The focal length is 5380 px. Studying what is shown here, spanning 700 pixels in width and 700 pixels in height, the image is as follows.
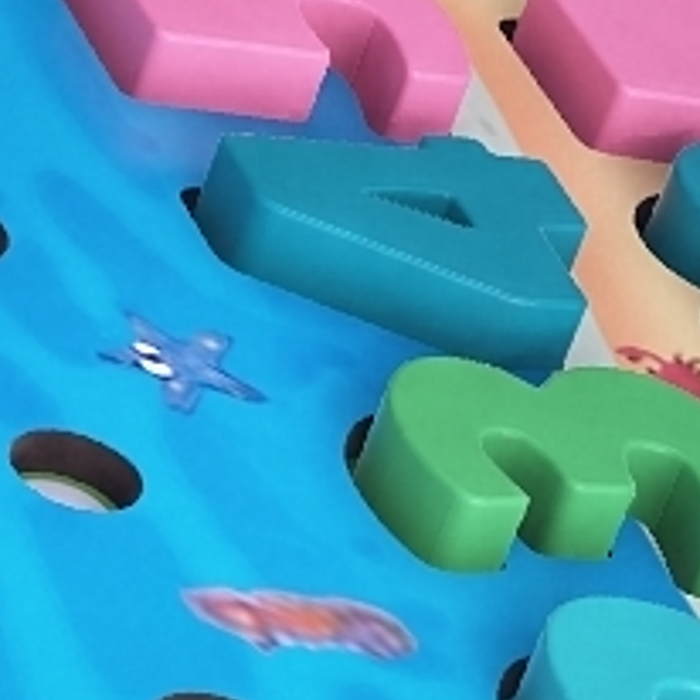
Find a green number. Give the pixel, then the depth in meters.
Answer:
[440, 429], 0.480 meters

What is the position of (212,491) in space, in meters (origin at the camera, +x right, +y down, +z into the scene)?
(-0.012, 0.012, 0.473)

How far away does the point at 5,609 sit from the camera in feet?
1.468

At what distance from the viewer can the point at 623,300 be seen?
52.7 cm

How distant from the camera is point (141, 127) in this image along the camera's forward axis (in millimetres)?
525

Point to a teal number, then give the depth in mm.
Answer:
(657, 698), 457 mm

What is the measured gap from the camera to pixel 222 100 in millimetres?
534

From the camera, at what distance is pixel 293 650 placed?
0.456 metres

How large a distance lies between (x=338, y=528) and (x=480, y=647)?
1.8 centimetres

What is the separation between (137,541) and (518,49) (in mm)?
122

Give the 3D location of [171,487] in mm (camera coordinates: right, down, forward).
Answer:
(-16, 12, 472)

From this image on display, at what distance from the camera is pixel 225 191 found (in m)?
0.512

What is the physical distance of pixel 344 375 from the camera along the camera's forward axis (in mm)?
498

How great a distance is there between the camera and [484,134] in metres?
0.547

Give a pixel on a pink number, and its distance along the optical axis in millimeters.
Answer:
(229, 62), 531 millimeters

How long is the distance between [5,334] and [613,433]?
0.184 ft
